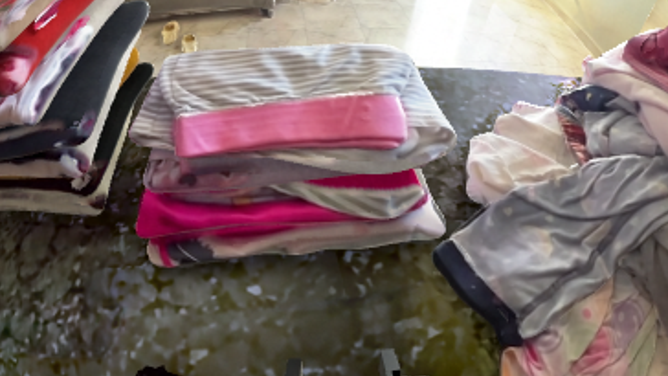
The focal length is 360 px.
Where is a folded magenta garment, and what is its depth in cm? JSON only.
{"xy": [388, 199], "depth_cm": 25.2}
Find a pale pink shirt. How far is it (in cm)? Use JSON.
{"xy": [531, 140], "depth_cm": 31.6}
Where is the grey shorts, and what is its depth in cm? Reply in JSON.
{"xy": [529, 283], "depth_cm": 23.6}
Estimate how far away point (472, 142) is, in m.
0.328
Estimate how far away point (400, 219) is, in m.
0.265
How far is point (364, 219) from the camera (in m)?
0.247
